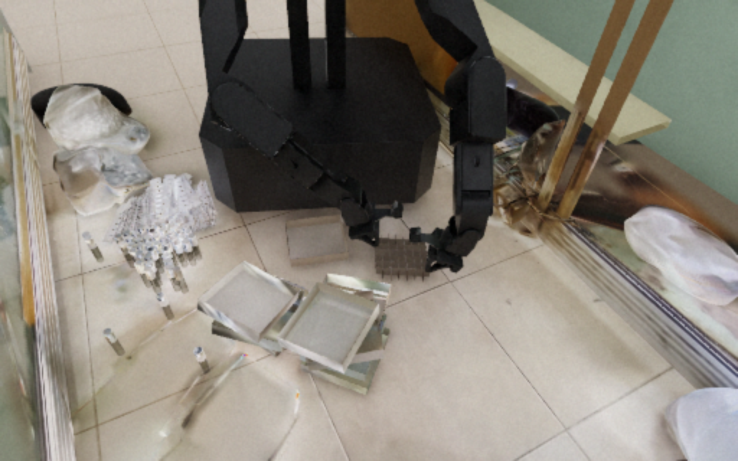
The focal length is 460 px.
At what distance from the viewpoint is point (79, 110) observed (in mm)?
1283

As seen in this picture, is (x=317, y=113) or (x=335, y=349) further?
(x=317, y=113)

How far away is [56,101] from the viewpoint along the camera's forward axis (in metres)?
1.244

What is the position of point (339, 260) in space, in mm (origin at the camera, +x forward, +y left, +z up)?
(1169, 75, -75)

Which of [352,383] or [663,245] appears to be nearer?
[352,383]

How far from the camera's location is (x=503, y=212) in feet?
4.193

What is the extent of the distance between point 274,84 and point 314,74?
0.127m

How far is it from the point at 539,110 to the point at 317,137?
68.9cm

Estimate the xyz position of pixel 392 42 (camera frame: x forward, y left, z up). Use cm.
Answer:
(151.4, -7.9, 62.2)

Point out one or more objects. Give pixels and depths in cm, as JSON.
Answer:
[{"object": "tray", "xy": [345, 321], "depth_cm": 89.9}, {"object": "white plastic bag", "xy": [678, 236], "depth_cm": 101.9}]

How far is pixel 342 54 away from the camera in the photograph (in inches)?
47.92

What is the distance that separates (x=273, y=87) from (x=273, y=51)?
227 mm

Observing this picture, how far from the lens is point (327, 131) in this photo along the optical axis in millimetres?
1138

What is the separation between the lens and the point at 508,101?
4.687 ft

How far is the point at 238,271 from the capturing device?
98.7 centimetres

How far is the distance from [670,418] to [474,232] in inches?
19.98

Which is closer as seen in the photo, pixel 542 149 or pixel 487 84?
pixel 487 84

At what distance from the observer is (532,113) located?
1346 millimetres
